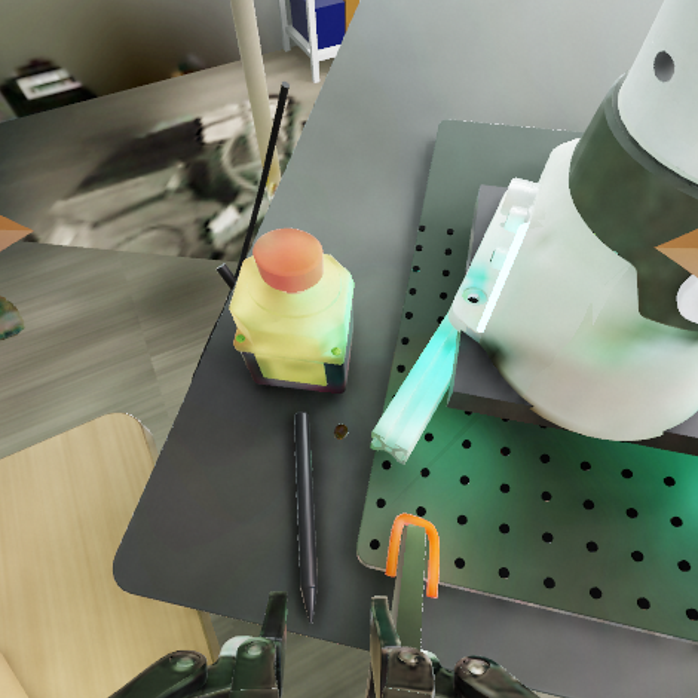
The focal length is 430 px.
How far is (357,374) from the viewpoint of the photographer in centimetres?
33.2

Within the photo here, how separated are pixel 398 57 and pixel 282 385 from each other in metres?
0.530

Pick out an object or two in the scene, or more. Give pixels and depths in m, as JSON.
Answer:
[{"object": "stop button", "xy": [293, 345], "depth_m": 0.273}, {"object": "pen", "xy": [302, 432], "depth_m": 0.292}]

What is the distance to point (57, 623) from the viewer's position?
0.356m

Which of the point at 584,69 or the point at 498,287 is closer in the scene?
the point at 498,287

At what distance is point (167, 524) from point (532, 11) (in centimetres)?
84.8

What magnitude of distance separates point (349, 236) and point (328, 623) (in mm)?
326

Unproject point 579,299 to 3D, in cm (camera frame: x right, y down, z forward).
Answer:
(10.9, -2.2, 20.6)

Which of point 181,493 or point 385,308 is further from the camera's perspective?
point 385,308

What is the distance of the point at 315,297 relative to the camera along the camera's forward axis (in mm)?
279

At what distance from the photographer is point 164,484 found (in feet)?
0.925

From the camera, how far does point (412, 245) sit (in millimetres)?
413

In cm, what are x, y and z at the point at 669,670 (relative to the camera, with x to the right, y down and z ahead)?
(17.6, 17.8, 22.0)

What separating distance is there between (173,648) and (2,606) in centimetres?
16.8

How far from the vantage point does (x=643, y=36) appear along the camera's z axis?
0.645m

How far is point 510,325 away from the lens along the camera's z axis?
0.814 feet

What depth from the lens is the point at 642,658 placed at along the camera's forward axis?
223 mm

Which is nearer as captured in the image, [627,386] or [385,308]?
[627,386]
